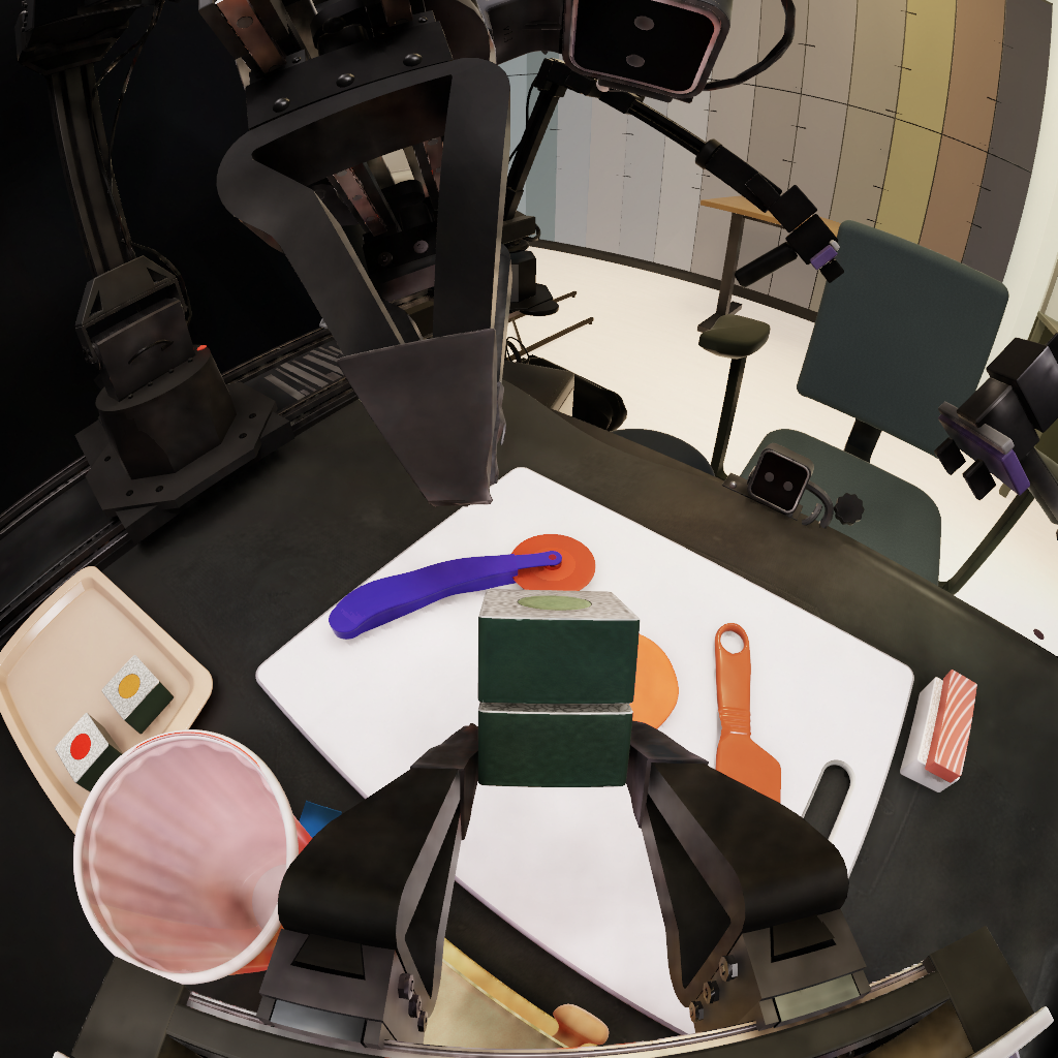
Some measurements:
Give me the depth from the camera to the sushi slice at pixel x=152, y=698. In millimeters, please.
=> Roughly 259 millimeters from the viewpoint.
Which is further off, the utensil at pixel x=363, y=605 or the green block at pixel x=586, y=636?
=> The more distant is the utensil.
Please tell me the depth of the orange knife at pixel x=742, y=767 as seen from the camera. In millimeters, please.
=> The depth is 254 millimeters.
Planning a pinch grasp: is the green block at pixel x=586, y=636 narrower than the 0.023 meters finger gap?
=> Nope.
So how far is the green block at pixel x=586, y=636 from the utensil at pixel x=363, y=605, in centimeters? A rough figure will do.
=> 24 centimeters
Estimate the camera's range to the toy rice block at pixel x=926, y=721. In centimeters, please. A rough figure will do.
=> Close to 25 centimeters.
